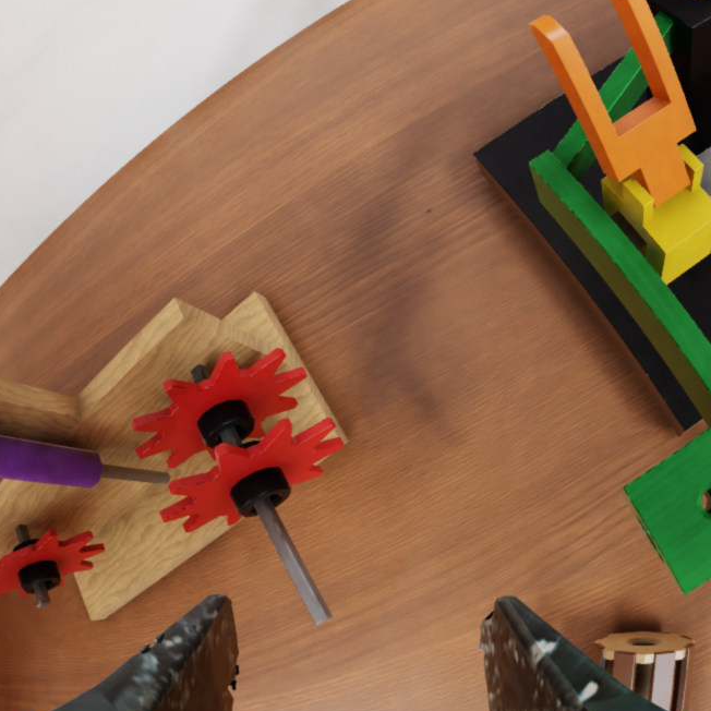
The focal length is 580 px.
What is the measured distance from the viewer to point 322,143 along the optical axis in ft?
1.17

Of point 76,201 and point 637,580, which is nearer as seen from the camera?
point 637,580

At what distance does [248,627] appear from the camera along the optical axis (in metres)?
0.29

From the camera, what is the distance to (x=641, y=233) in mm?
130

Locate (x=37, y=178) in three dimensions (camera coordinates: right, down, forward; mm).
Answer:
(-263, -151, 416)

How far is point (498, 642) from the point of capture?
3.23 inches

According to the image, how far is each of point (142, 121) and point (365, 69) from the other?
0.611 ft

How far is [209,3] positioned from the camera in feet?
1.15

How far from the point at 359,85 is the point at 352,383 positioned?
0.20 m

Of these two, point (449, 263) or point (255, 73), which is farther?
point (255, 73)

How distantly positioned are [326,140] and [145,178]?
0.542 ft

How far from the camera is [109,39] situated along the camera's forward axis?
1.122 feet

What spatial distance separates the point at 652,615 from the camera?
0.21 m

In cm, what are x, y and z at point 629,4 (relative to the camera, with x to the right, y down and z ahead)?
(5.5, -7.2, 9.3)

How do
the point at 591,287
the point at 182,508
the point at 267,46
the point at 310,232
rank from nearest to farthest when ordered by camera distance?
1. the point at 182,508
2. the point at 591,287
3. the point at 310,232
4. the point at 267,46

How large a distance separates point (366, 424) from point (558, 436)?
0.320ft

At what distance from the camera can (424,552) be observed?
0.27 meters
